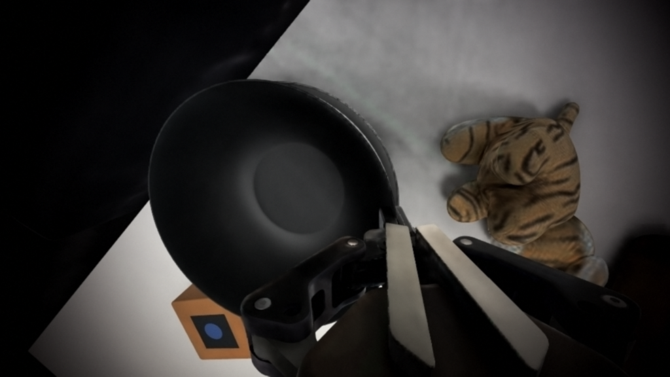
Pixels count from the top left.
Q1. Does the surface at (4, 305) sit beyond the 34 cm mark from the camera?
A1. yes

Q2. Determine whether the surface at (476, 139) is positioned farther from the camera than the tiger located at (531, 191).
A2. yes

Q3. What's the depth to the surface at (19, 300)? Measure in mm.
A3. 646 mm

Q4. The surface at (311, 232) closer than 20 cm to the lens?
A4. no

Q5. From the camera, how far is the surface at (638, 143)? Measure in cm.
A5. 19.8 cm

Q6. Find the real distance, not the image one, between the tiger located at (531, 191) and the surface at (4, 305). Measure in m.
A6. 1.059 m

